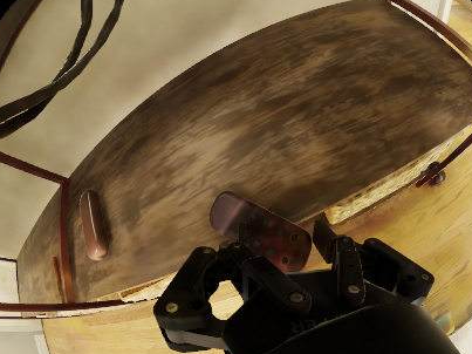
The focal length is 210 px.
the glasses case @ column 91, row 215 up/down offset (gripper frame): 31 millimeters down
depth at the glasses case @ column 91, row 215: 284 millimeters
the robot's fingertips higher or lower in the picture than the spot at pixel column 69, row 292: higher
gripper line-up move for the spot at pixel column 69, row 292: 388 millimeters to the left, 192 millimeters down
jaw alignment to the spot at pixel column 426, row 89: 204 millimeters to the right, 162 millimeters up
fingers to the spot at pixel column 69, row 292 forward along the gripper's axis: 74 millimeters
